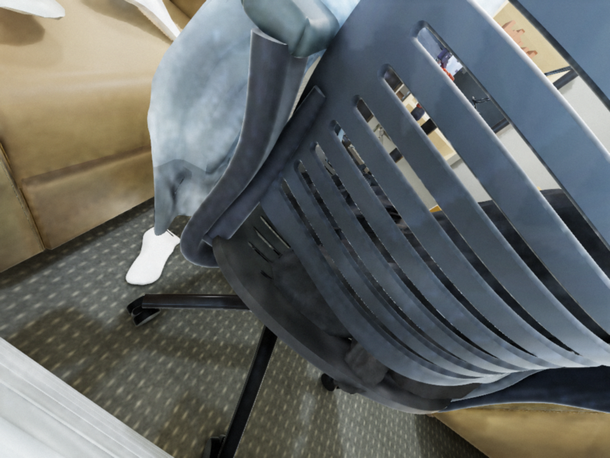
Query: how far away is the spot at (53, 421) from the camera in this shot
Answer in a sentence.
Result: Along the camera's viewing axis, the spot at (53, 421) is 4.2 inches out.
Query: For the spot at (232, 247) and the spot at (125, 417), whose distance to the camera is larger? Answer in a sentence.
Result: Between the spot at (232, 247) and the spot at (125, 417), the more distant from the lens is the spot at (125, 417).
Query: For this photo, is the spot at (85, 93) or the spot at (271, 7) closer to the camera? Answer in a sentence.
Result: Comparing how far the spot at (85, 93) and the spot at (271, 7) are from the camera, the nearer is the spot at (271, 7).
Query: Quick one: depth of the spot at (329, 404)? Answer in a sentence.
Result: Seen from the camera, the spot at (329, 404) lies at a depth of 28.8 inches.
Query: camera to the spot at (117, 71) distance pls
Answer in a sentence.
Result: In this image, the depth of the spot at (117, 71) is roughly 14.5 inches.
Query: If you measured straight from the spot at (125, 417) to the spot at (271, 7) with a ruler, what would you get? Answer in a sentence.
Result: The spot at (125, 417) and the spot at (271, 7) sit about 28.5 inches from each other.
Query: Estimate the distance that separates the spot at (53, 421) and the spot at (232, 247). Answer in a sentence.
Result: The spot at (53, 421) and the spot at (232, 247) sit about 7.8 inches from each other.
